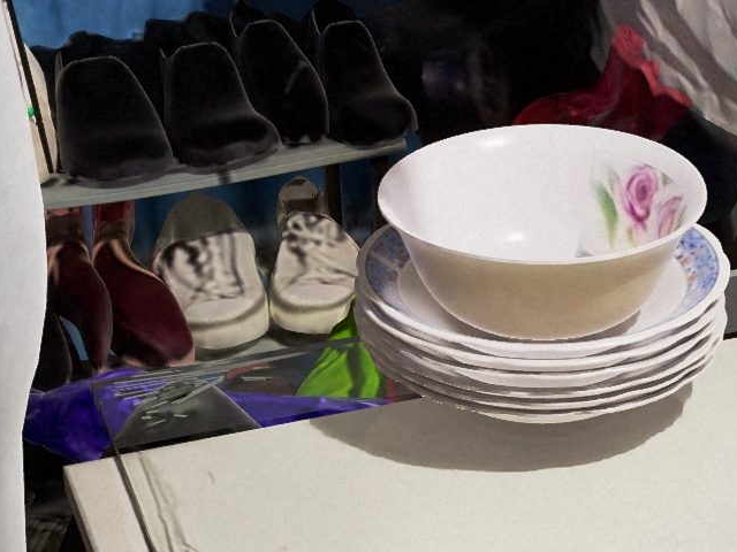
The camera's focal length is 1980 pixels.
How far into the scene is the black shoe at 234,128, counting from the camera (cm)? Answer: Roughly 180 cm
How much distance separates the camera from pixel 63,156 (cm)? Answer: Roughly 182 cm
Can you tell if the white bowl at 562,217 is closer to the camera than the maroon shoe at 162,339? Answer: Yes
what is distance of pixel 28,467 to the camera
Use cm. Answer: Roughly 197 cm
